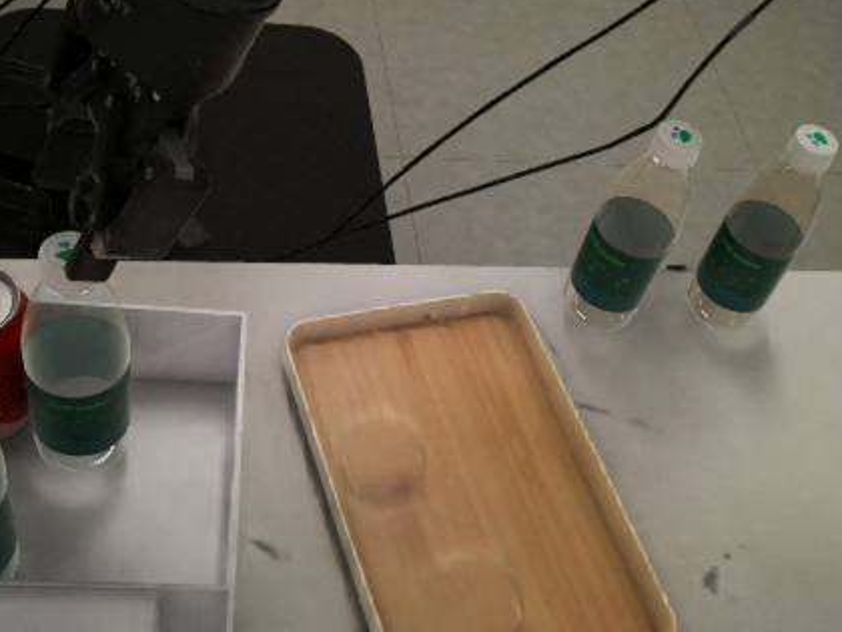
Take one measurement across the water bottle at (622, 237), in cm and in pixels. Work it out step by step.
True span ≈ 6.0 cm
Opposite edges: (591, 222), (665, 259)
Apparent span = sqrt((665 - 591)^2 + (259 - 222)^2) = 83 px
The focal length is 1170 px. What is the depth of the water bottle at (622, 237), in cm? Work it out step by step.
Distance from the camera = focal length * true span / apparent span = 1170 * 6.0 / 83 = 84.6 cm
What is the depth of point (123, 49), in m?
0.502
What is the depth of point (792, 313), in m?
0.970
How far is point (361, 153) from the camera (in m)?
1.548
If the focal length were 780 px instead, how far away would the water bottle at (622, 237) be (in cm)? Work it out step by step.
Distance from the camera = focal length * true span / apparent span = 780 * 6.0 / 83 = 56.4 cm
